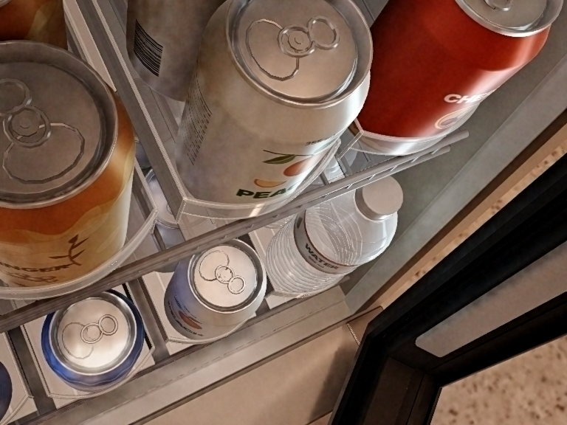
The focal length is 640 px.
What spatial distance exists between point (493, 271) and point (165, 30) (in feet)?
0.860

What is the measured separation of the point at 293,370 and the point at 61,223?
0.506 m

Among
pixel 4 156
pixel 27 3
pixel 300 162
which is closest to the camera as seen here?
pixel 4 156

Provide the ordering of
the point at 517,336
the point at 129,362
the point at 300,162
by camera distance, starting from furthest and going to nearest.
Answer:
the point at 517,336
the point at 129,362
the point at 300,162

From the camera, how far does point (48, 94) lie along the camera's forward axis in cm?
19.9

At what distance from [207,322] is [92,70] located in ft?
0.902

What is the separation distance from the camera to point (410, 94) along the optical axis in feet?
0.973

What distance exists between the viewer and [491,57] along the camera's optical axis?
0.261 meters

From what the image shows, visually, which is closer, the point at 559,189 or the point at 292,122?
the point at 292,122

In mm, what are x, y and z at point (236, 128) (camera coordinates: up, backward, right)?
(31, -232, -17)

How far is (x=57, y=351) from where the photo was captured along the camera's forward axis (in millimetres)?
406

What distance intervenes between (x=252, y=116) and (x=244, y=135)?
0.037 feet

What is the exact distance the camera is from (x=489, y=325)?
1.434 ft

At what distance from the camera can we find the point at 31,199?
191mm

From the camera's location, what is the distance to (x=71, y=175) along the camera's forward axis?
19.4cm

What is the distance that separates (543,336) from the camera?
42.4cm

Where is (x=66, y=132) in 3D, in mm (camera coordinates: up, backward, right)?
(25, -197, -66)

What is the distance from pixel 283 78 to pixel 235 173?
5.8 cm

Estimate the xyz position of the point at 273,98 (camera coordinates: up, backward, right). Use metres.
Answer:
(0.038, -0.215, -0.003)

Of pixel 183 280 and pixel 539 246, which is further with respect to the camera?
pixel 183 280

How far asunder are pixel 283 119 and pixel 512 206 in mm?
213

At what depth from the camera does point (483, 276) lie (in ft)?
1.420
